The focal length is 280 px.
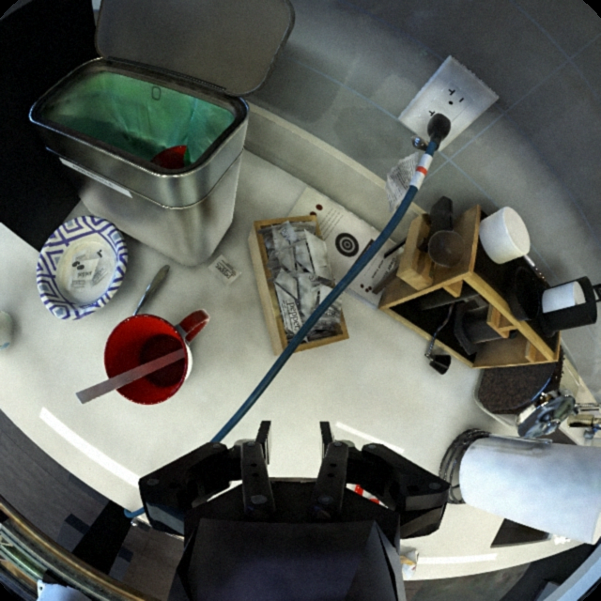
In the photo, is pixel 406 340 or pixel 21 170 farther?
pixel 406 340

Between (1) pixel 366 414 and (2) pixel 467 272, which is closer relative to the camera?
(2) pixel 467 272

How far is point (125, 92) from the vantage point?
23.0cm

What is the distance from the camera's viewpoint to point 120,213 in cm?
29.2

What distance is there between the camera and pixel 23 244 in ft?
0.997

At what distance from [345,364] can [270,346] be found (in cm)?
11.7

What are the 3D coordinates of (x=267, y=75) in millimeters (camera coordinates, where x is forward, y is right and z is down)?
(193, -29, -196)

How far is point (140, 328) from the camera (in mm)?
283

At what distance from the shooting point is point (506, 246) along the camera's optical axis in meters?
0.263

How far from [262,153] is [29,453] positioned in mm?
1636

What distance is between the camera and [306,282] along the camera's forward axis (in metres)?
0.348

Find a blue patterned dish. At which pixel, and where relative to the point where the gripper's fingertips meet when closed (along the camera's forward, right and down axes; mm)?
(107, 236), offset (146, -273, -188)

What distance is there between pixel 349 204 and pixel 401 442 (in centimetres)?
41.7

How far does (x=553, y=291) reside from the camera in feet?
0.964

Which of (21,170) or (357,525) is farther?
(21,170)

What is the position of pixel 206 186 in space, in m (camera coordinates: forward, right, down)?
(0.223, -0.082, -0.099)

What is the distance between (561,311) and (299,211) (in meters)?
0.430

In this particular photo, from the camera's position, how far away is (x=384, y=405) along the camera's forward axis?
42.4 cm

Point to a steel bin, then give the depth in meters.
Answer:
(163, 49), 0.180 meters
